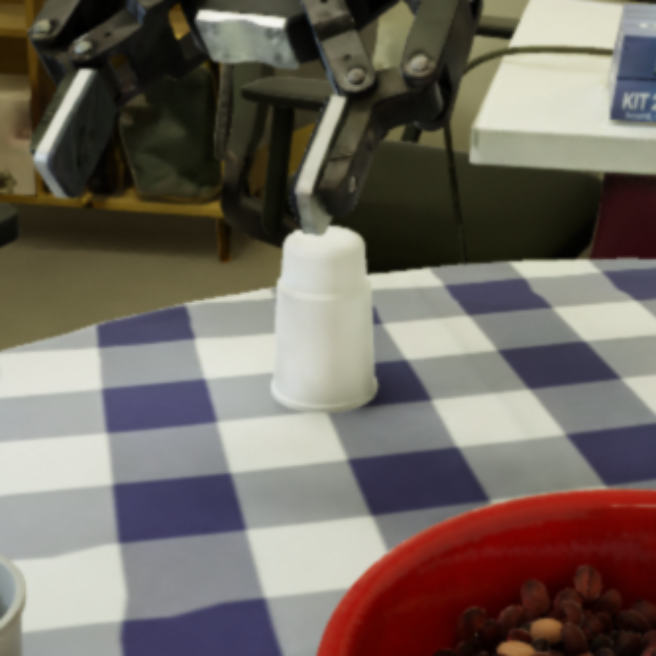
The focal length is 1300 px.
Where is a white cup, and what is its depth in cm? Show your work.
Location: (313, 340)
Edges: (275, 319), (373, 319)
Size in pixels = 373 - 275 = 98 px
Actual size ≈ 4.0 cm
Distance = focal length × actual size / size in pixels = 1300 × 4.0 / 98 = 53.1 cm
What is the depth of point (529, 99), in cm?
105.8
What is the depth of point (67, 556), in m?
0.430
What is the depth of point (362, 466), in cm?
49.0
